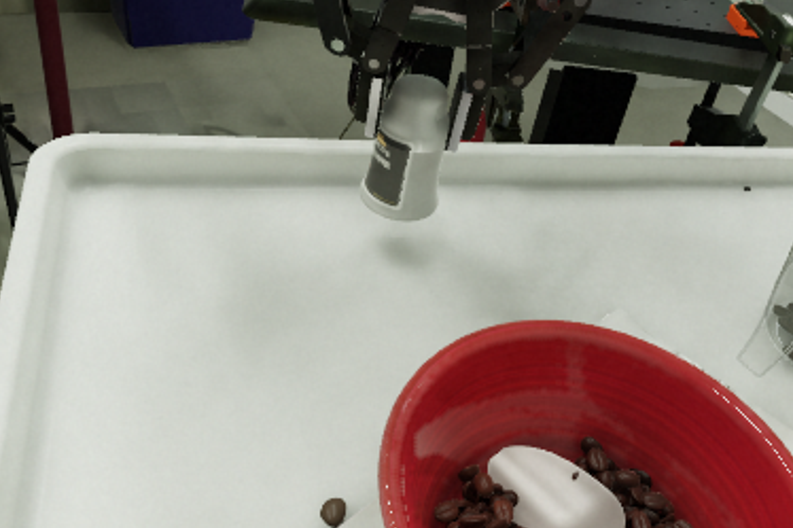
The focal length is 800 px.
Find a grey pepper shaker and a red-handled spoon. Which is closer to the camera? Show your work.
Grey pepper shaker: at (416, 149), depth: about 40.0 cm
Red-handled spoon: at (562, 503), depth: about 32.8 cm
Depths: 32.8 < 40.0
Closer to the camera: red-handled spoon
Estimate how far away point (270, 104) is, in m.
1.967
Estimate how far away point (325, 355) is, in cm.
38.7
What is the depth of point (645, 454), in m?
0.346
